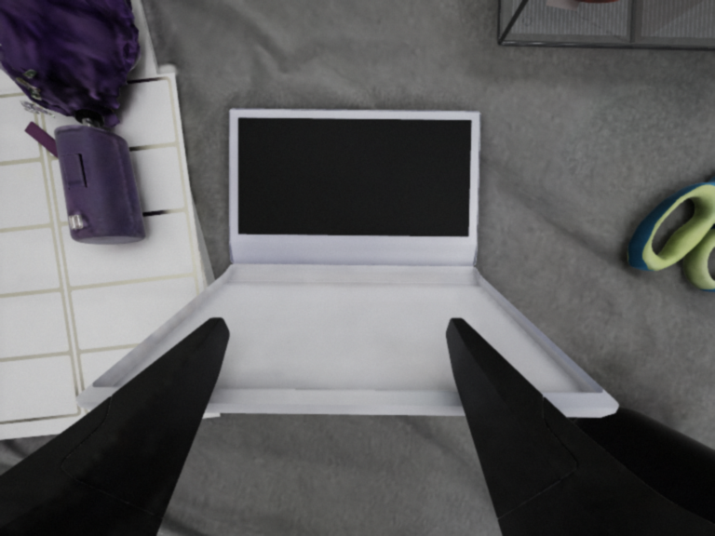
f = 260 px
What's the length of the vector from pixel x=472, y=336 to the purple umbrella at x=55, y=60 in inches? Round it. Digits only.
11
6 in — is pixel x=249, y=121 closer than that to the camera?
nope
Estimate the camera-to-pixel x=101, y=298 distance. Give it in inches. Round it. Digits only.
8
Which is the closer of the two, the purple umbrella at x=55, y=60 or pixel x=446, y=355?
pixel x=446, y=355
